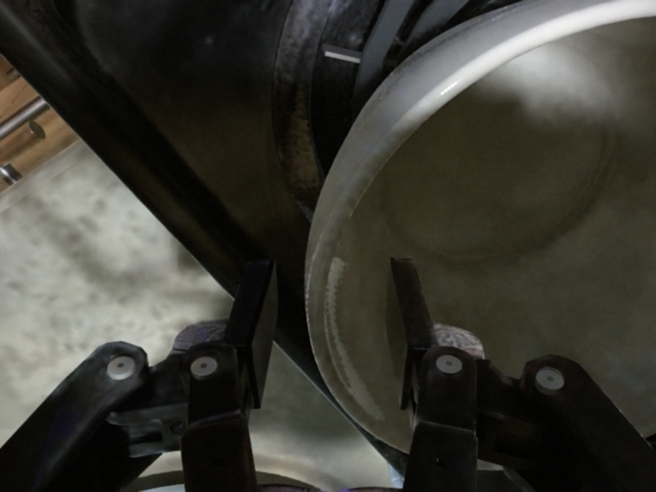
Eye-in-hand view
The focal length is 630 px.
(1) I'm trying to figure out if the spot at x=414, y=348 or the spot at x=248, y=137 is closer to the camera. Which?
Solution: The spot at x=414, y=348
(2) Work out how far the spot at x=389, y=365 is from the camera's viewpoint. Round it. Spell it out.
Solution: Twenty-two centimetres
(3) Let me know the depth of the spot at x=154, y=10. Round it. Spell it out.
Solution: Twenty-one centimetres
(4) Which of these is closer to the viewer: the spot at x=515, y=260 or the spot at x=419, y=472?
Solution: The spot at x=419, y=472
